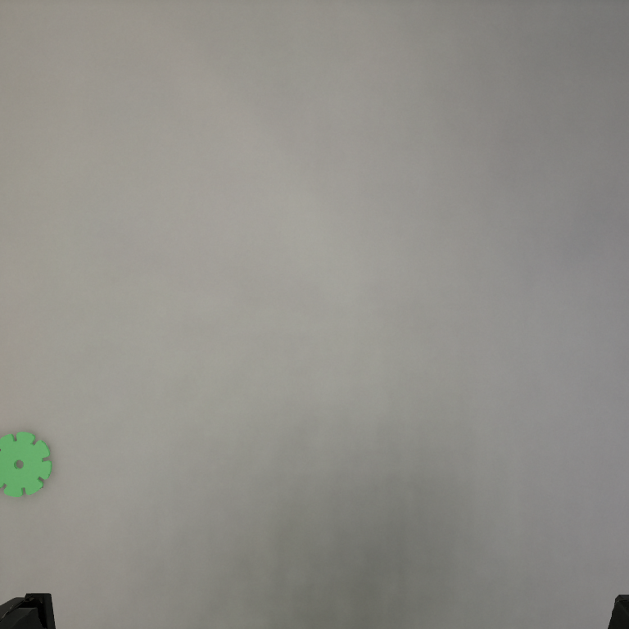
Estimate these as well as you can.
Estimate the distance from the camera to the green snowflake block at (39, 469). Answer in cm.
33.7 centimeters

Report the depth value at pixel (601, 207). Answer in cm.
34.1 centimeters

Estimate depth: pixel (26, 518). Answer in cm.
33.8 centimeters

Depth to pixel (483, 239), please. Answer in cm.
34.1 centimeters

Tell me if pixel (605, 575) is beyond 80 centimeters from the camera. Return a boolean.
false

